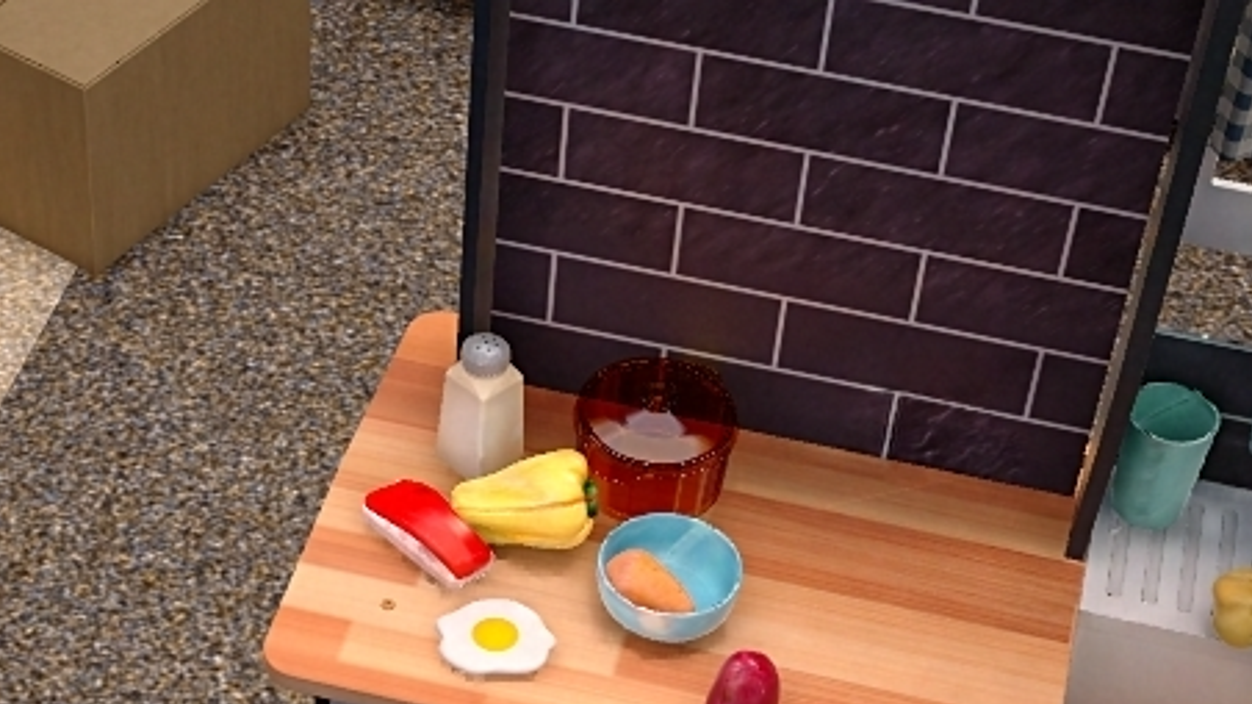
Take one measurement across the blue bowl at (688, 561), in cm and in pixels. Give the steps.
True size: about 7.5 cm
Edges: (598, 577), (741, 577)
Size in the image = 741 - 598 = 143 px
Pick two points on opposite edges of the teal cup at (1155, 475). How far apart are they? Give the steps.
True size: about 7.7 cm
Edges: (1139, 526), (1186, 385)
Size in the image = sqrt((1186 - 1139)^2 + (526 - 385)^2) = 149 px
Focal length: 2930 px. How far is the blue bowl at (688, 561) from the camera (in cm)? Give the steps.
Distance from the camera = focal length * true size / size in the image = 2930 * 7.5 / 143 = 153.7 cm
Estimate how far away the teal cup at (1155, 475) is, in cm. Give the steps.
Distance from the camera = focal length * true size / size in the image = 2930 * 7.7 / 149 = 151.4 cm
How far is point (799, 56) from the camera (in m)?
1.402
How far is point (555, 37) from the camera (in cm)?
142.8
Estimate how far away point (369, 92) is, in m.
2.651
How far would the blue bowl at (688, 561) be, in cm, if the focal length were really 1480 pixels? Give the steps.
Distance from the camera = focal length * true size / size in the image = 1480 * 7.5 / 143 = 77.6 cm
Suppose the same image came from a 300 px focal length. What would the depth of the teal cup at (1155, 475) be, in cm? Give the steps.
Distance from the camera = focal length * true size / size in the image = 300 * 7.7 / 149 = 15.5 cm
